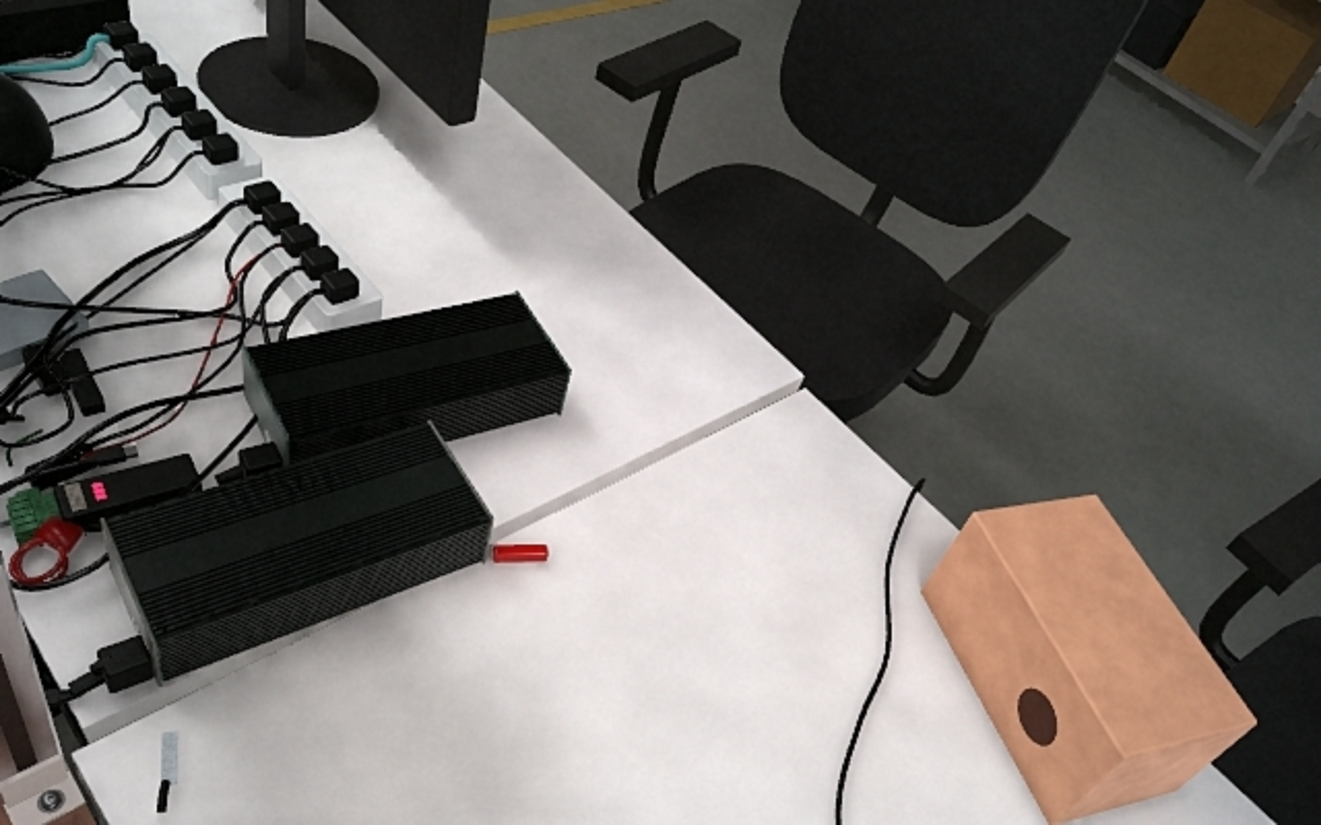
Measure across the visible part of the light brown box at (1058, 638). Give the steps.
Physical size ~ 26.1 cm
Opposite edges: (970, 515), (1168, 793)
Size in pixels = sqrt((1168 - 970)**2 + (793 - 515)**2) = 341 px
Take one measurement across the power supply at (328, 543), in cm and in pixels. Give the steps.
Physical size ~ 25.8 cm
Opposite edges: (125, 604), (480, 498)
Size in pixels = sqrt((480 - 125)**2 + (604 - 498)**2) = 370 px
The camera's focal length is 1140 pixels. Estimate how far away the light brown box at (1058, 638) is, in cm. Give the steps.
Distance from the camera = focal length * physical size / size in pixels = 1140 * 26.1 / 341 = 87.3 cm
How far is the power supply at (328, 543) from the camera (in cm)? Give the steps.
Distance from the camera = focal length * physical size / size in pixels = 1140 * 25.8 / 370 = 79.5 cm
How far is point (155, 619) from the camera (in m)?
0.763
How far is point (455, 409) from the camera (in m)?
0.968
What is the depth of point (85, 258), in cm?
105.7
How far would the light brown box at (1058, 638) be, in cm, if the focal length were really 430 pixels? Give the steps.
Distance from the camera = focal length * physical size / size in pixels = 430 * 26.1 / 341 = 32.9 cm
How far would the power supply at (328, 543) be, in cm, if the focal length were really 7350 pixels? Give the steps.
Distance from the camera = focal length * physical size / size in pixels = 7350 * 25.8 / 370 = 512.5 cm
